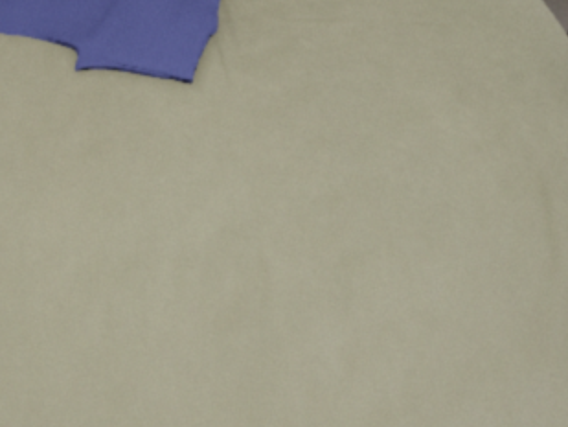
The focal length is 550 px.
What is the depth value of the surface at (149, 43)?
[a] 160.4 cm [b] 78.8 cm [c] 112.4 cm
[b] 78.8 cm
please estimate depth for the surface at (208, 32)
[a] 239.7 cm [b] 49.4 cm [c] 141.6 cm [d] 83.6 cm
[d] 83.6 cm
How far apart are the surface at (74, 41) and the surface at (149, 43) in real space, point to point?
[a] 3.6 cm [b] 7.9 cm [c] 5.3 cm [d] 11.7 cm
[d] 11.7 cm
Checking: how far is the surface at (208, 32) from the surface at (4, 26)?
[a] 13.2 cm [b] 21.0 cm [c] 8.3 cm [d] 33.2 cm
[d] 33.2 cm
